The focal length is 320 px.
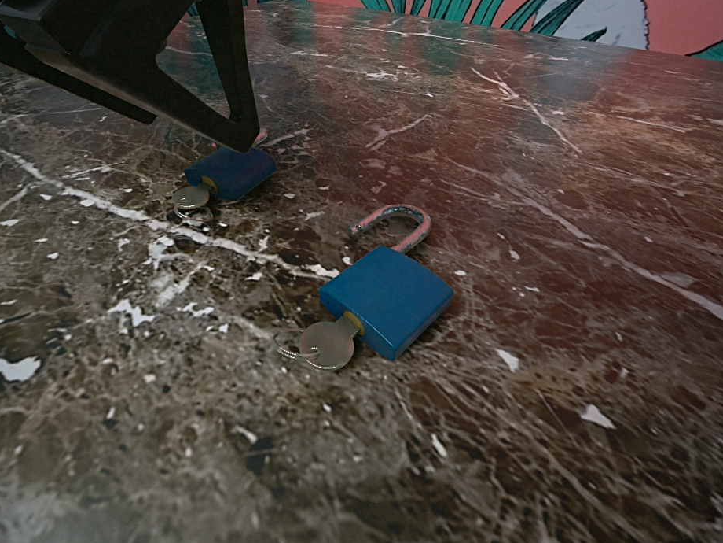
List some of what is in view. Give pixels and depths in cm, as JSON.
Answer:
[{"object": "key", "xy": [340, 349], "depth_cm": 10.5}, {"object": "blue padlock", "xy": [398, 301], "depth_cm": 11.2}]

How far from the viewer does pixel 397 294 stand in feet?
0.37

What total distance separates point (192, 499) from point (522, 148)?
245 mm

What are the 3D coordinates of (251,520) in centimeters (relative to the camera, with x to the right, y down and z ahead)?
(-2.9, 6.5, 8.3)

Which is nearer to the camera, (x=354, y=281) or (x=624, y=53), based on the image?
(x=354, y=281)

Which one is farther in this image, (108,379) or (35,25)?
(108,379)

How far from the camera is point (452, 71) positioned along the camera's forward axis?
0.32 metres

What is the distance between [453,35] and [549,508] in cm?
48.2

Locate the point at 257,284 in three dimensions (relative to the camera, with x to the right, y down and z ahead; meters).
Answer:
(-0.045, 0.006, 0.135)

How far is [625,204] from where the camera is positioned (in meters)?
0.18

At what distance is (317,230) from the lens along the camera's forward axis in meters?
0.16

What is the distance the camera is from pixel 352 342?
4.22 inches

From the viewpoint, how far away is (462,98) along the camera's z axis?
0.27m

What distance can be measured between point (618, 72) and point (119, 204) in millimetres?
428

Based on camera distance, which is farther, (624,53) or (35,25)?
(624,53)

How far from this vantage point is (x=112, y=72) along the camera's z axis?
2.97 inches

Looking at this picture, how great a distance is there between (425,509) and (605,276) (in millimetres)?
120

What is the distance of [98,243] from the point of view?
0.493ft
